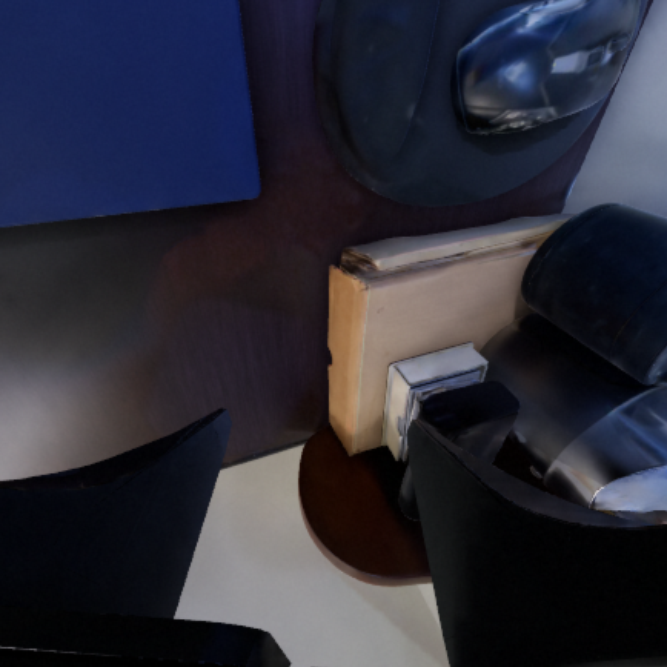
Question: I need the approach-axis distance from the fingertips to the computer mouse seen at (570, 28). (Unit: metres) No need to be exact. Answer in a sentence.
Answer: Ignoring sideways offset, the computer mouse seen at (570, 28) is ahead of the fingertips along the gripper's pointing direction by 0.19 metres.

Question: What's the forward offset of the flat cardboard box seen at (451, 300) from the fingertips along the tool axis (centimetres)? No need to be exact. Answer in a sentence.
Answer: To be level with the flat cardboard box seen at (451, 300), the gripper must still advance 15 centimetres.

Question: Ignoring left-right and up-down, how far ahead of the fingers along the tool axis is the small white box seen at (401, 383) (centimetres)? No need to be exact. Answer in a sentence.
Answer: The gripper's remaining advance to be level with the small white box seen at (401, 383) is 11 centimetres.

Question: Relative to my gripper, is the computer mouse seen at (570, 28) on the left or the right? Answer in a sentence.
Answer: To grasp the computer mouse seen at (570, 28), the jaws have to slide right.

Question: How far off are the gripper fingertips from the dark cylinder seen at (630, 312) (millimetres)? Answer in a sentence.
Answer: The straight-line distance between the gripper tips and the dark cylinder seen at (630, 312) is 218 millimetres.

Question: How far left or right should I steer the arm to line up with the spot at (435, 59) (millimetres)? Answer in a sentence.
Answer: The TCP must translate sideways to align with the spot at (435, 59), by 59 millimetres right.

